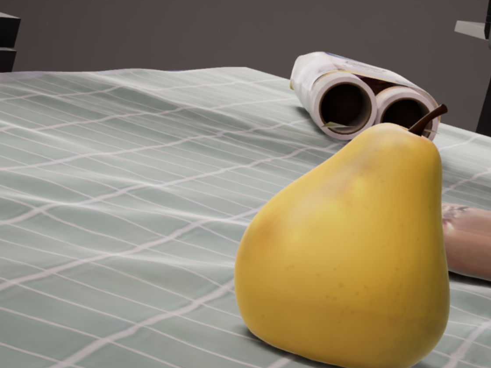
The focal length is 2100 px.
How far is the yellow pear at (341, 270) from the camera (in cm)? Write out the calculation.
True size ≈ 7.8 cm
Edge pixels: (340, 150), (343, 367)
Apparent size = √((343 − 340)² + (367 − 150)²) = 217 px
Depth = focal length × true size / apparent size = 2100 × 7.8 / 217 = 75.5 cm
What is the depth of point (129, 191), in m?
1.01
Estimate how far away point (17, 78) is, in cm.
136.4
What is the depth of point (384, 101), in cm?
154.5
